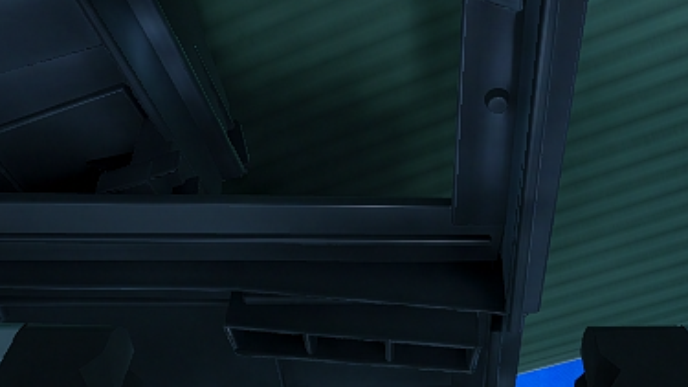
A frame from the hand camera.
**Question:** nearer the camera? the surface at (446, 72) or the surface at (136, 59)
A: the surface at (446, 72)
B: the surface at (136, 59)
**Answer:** B: the surface at (136, 59)

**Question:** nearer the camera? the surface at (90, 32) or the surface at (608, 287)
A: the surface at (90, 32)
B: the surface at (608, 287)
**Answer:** A: the surface at (90, 32)

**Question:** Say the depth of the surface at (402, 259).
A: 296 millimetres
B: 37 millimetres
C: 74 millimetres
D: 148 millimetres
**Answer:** D: 148 millimetres

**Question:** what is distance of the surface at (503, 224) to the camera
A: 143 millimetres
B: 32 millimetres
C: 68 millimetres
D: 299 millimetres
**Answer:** A: 143 millimetres

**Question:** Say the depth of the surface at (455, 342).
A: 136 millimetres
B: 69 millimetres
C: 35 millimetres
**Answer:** A: 136 millimetres

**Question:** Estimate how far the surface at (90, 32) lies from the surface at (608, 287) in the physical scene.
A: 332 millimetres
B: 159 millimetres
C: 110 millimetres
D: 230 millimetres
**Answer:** B: 159 millimetres

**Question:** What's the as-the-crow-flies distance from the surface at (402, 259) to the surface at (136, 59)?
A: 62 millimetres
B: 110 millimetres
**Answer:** A: 62 millimetres

